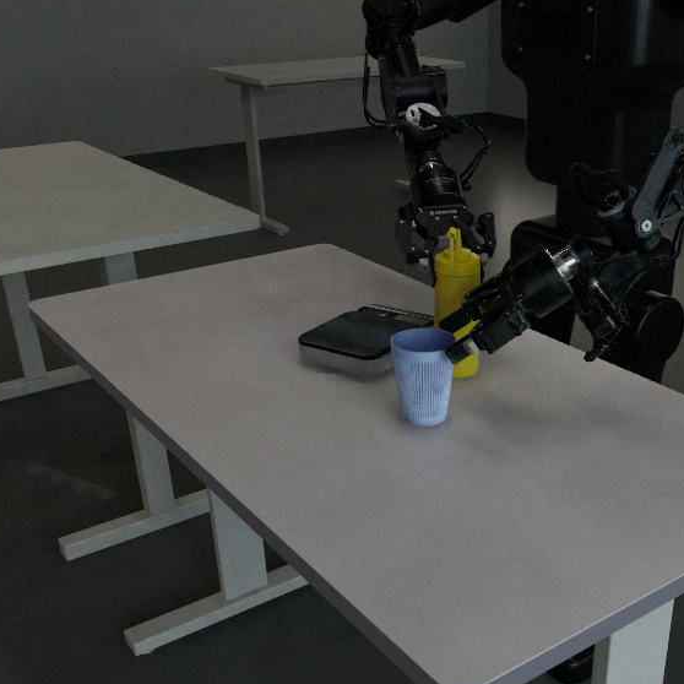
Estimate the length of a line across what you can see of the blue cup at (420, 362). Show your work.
Real size ≈ 12.6 cm
Edge pixels: (412, 425), (425, 327)
Apparent size = √((425 - 412)² + (425 - 327)²) = 99 px
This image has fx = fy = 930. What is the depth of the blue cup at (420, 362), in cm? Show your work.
Distance = focal length × real size / apparent size = 930 × 12.6 / 99 = 118.4 cm
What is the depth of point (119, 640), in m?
1.949
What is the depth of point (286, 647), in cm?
192.8
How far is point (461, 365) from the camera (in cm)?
129.7
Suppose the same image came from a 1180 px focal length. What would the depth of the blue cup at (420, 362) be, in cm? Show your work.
Distance = focal length × real size / apparent size = 1180 × 12.6 / 99 = 150.2 cm
